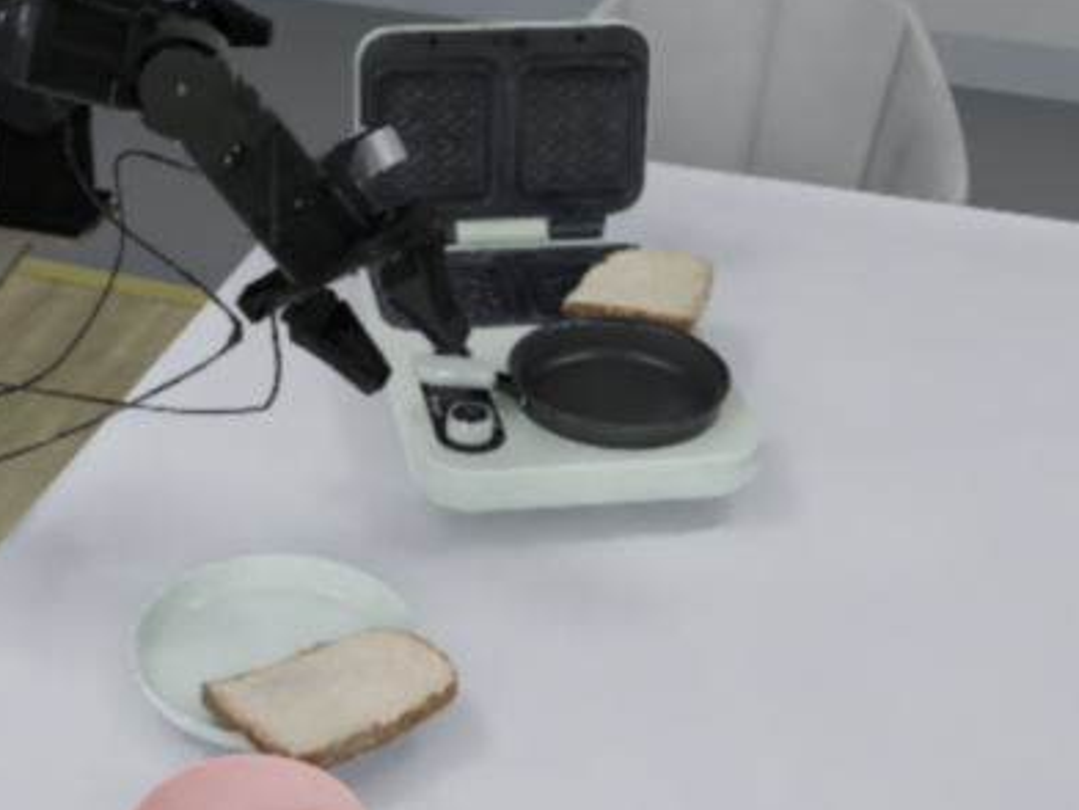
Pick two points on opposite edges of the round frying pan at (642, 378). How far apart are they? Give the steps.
True size ≈ 22.6 cm
Edges: (430, 382), (728, 382)
Size in the image = 728 - 430 = 298 px
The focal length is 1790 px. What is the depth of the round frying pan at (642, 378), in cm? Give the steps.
Depth = focal length × true size / size in the image = 1790 × 22.6 / 298 = 135.8 cm
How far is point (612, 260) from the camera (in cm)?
149.3
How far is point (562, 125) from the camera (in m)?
1.521
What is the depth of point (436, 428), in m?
1.277
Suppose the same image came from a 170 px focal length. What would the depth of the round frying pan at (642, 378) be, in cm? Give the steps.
Depth = focal length × true size / size in the image = 170 × 22.6 / 298 = 12.9 cm
